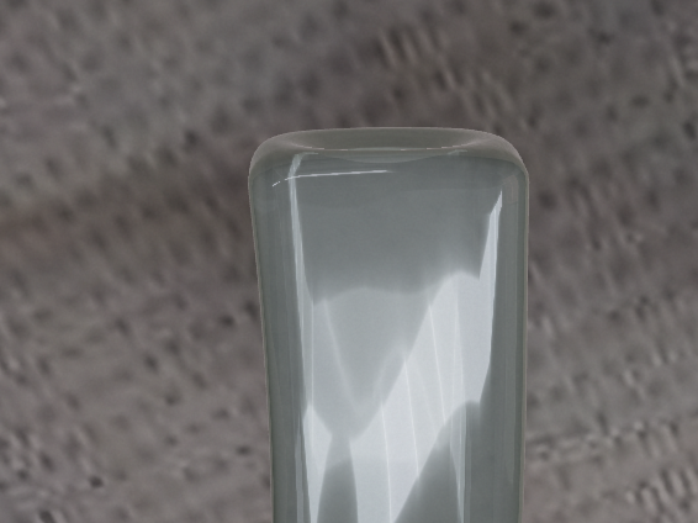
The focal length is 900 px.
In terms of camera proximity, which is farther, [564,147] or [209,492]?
[209,492]

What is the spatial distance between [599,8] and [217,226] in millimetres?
110

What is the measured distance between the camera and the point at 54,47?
0.732ft

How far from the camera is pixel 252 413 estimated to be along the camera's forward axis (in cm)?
24.5

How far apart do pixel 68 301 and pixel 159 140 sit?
5.0 centimetres

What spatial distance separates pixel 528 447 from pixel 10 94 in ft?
0.537

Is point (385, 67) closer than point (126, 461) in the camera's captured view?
Yes

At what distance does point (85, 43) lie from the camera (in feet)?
0.731

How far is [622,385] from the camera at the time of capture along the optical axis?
0.241 m

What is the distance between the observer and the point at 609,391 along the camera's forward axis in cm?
24.1

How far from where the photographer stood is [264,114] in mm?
225

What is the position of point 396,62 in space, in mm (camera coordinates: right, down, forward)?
(12, -49, 222)

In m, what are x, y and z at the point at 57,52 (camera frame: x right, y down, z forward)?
(-0.072, -0.052, 0.223)

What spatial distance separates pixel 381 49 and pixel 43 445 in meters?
0.140

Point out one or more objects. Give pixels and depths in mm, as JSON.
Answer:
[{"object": "clear bottle", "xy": [440, 439], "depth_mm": 180}]

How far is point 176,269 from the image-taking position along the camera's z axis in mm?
236

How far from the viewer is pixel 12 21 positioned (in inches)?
8.72
